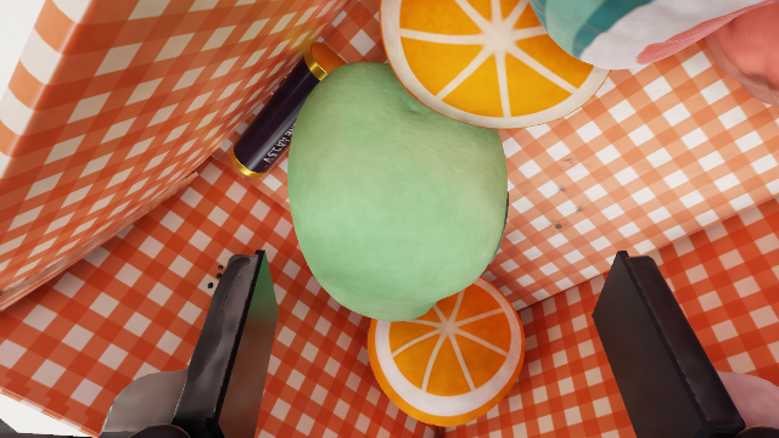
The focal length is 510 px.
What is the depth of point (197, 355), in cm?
8.4
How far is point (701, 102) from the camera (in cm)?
14.0
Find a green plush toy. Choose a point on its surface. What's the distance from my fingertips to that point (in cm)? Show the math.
Where the fingertips would meet: at (433, 254), depth ≈ 11.7 cm
Green plush toy: at (368, 223), depth ≈ 11.4 cm
Ahead = object depth - fingertip depth = 11.4 - 11.7 = -0.3 cm
Right of the fingertips ≈ -1.5 cm
Down from the fingertips ≈ -0.7 cm
Total distance = √(ahead² + right² + down²) = √((-0.3)² + (-1.5)² + (-0.7)²) = 1.7 cm
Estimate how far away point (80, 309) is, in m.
0.142
